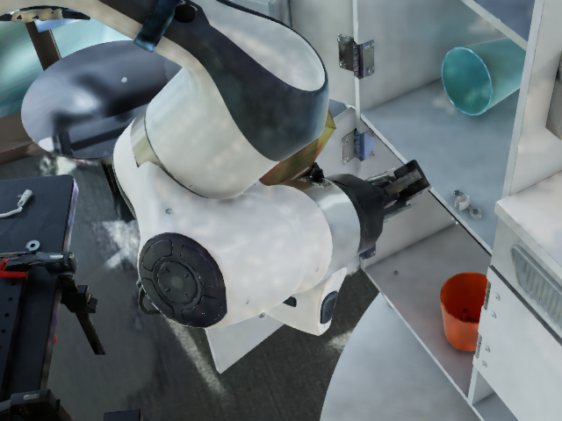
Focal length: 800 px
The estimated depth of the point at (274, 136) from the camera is 52.4 cm.
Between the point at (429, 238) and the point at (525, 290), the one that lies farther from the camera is the point at (429, 238).
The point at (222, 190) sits 57.1 cm from the camera.
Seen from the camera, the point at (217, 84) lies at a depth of 51.4 cm.
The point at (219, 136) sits 53.2 cm from the camera.
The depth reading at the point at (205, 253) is 51.7 cm.
